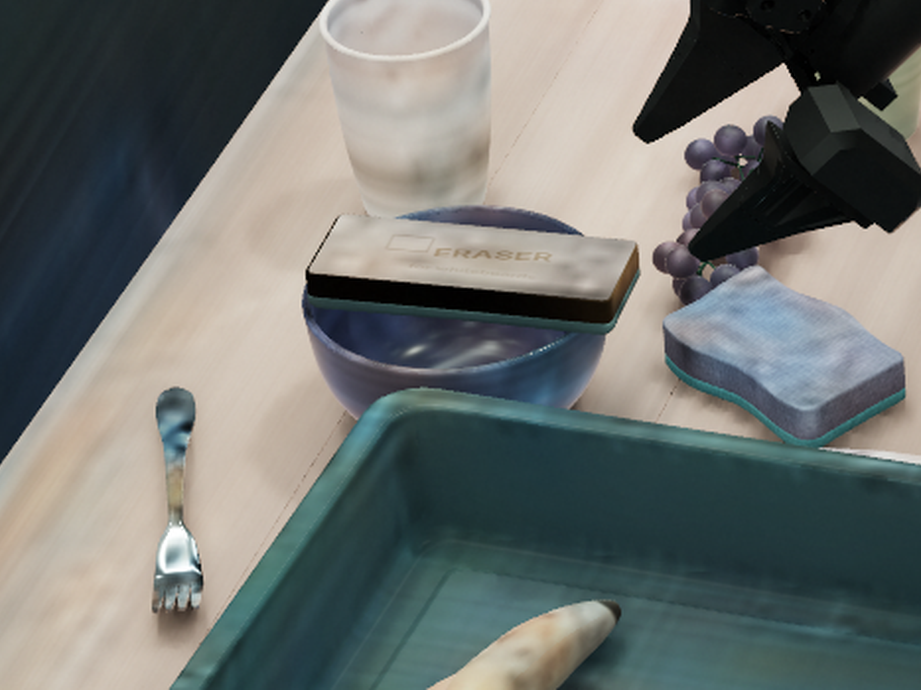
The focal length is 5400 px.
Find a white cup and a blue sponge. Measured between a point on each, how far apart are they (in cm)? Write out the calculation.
White cup: pixel (434, 150), depth ≈ 267.1 cm
Blue sponge: pixel (758, 324), depth ≈ 257.2 cm
Offset across the image ≈ 17.9 cm
Depth offset = 267.1 - 257.2 = 9.9 cm
Distance = sqrt(offset across the image^2 + depth offset^2) = sqrt(17.9^2 + 9.9^2) = 20.5 cm
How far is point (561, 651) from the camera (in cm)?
236.1
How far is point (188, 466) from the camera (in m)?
2.552
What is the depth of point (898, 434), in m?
2.531
